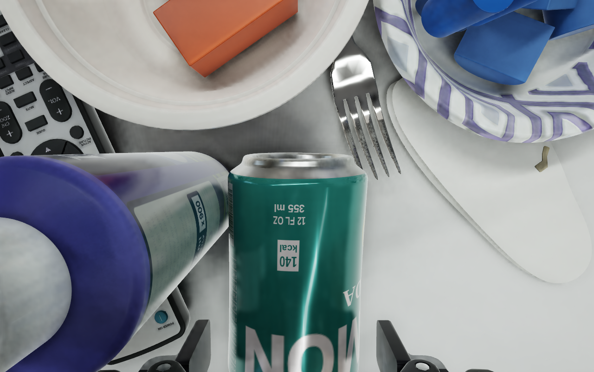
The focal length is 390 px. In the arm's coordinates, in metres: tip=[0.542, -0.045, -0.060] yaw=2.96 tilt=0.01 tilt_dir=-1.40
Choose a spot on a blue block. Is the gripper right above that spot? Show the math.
Blue block: pixel (509, 36)
Where the gripper would land: (294, 308)
Error right in the image ≈ 0.104 m
Error up in the image ≈ 0.145 m
Image right, in the arm's axes = (cos(yaw), sin(yaw)) = (cos(2.96), sin(2.96)) = (-0.984, 0.181)
Image up, in the arm's axes = (-sin(yaw), cos(yaw)) = (-0.181, -0.984)
Move = error right * image right + error up * image up = 0.104 * (-0.984, 0.181) + 0.145 * (-0.181, -0.984) = (-0.129, -0.124) m
Target = tip + move = (0.542, -0.045) + (-0.129, -0.124) = (0.413, -0.169) m
Length of the move = sqrt((-0.129)^2 + (-0.124)^2) = 0.179 m
Lined up (within 0.02 m)? 0.179 >= 0.02, so no
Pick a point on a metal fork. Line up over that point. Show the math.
Metal fork: pixel (355, 77)
Where the gripper would land: (294, 308)
Error right in the image ≈ 0.032 m
Error up in the image ≈ 0.129 m
Image right, in the arm's axes = (cos(yaw), sin(yaw)) = (cos(2.96), sin(2.96)) = (-0.984, 0.181)
Image up, in the arm's axes = (-sin(yaw), cos(yaw)) = (-0.181, -0.984)
Move = error right * image right + error up * image up = 0.032 * (-0.984, 0.181) + 0.129 * (-0.181, -0.984) = (-0.055, -0.121) m
Target = tip + move = (0.542, -0.045) + (-0.055, -0.121) = (0.487, -0.166) m
Length of the move = sqrt((-0.055)^2 + (-0.121)^2) = 0.133 m
Lined up to begin with (within 0.02 m)? 0.133 >= 0.02, so no
